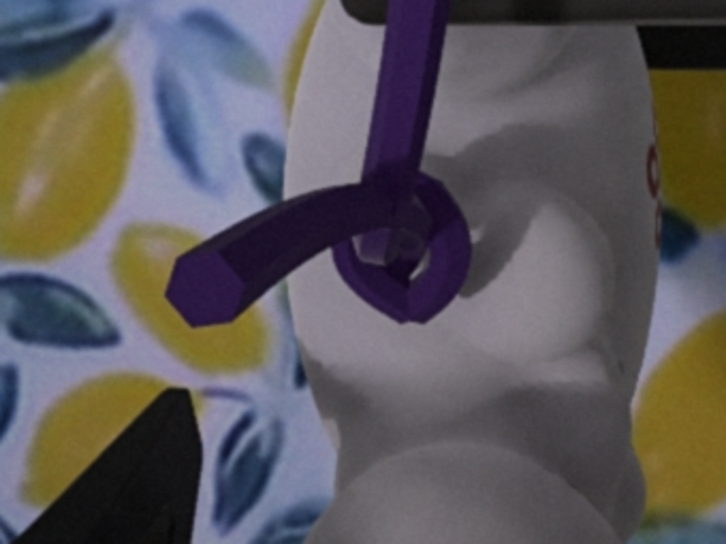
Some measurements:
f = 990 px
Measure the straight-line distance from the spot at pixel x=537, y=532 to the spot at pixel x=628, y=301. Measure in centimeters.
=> 4.2 cm.
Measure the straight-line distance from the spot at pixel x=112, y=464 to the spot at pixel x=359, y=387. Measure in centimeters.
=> 3.1 cm.
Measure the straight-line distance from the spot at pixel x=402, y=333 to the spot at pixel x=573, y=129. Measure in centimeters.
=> 3.2 cm.
